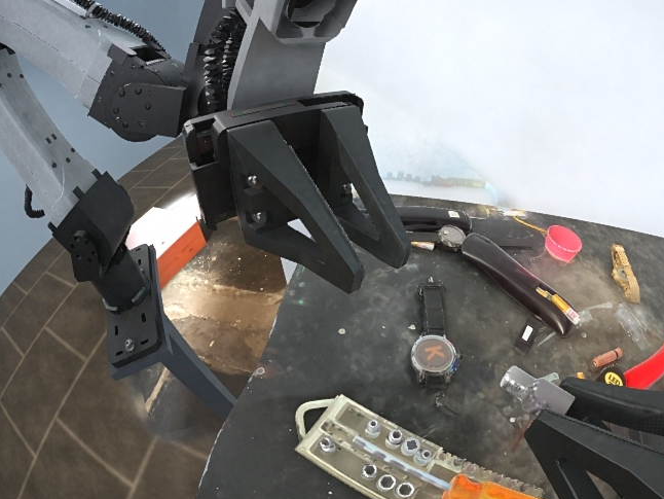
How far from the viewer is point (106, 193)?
9.39 inches

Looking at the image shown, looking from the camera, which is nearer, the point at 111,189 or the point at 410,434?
the point at 410,434

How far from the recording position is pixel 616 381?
0.168 meters

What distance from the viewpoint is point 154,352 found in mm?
263

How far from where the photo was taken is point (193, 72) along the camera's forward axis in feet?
0.550

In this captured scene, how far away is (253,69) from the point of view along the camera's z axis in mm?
113

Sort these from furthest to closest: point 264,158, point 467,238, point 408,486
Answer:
point 467,238 > point 408,486 > point 264,158

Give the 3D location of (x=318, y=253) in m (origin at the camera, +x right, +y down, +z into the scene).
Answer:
(-0.006, 0.002, 0.125)

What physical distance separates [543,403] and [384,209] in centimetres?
9.2

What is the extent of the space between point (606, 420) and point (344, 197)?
0.160 metres

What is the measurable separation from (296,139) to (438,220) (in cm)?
29.7

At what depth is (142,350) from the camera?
25.4 centimetres

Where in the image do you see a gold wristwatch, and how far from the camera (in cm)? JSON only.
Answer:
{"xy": [624, 274], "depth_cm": 28.8}

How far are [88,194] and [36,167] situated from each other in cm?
6.6

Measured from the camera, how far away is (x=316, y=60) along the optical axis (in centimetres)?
12.4

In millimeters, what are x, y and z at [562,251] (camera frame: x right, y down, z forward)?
(305, 3, 313)

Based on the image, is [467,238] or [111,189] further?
[467,238]

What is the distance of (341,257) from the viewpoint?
0.104m
